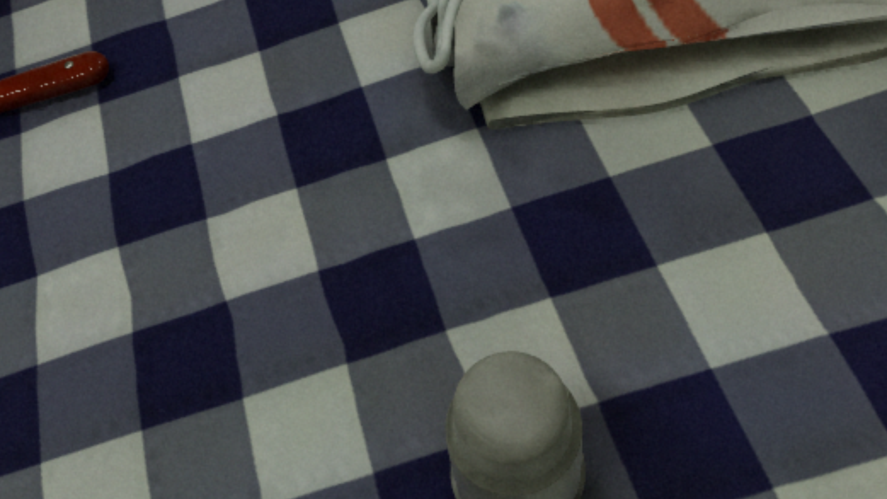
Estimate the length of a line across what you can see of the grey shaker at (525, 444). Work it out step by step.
Physical size ≈ 3.7 cm
Endpoints: (449, 454), (581, 437)
Size in pixels = √((581 - 449)² + (454 - 437)²) = 133 px
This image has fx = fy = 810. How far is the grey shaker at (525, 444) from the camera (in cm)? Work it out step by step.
Depth = focal length · physical size / size in pixels = 810 · 3.7 / 133 = 22.5 cm
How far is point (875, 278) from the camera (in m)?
0.28
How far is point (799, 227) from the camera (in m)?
0.30
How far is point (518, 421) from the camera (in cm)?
21.1
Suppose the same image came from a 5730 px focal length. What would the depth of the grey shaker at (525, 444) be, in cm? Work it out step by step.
Depth = focal length · physical size / size in pixels = 5730 · 3.7 / 133 = 159.4 cm
